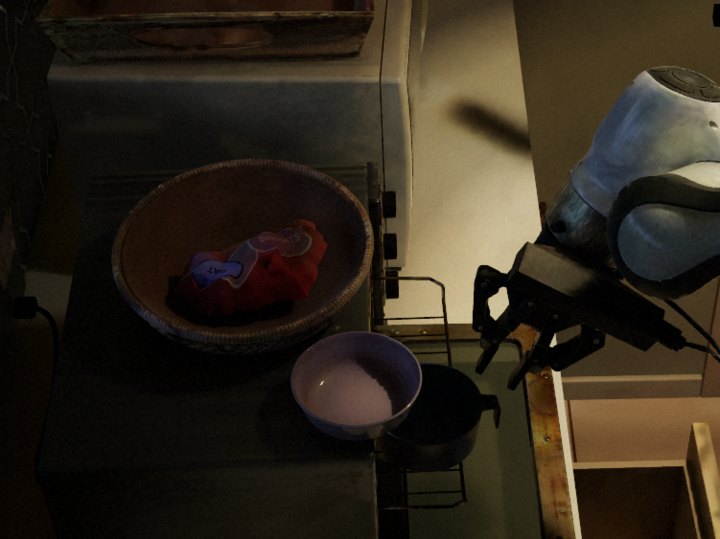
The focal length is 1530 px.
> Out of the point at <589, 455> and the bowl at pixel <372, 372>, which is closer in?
the bowl at pixel <372, 372>
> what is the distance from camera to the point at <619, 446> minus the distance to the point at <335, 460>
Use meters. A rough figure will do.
1.5m
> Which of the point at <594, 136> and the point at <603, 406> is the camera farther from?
the point at <603, 406>
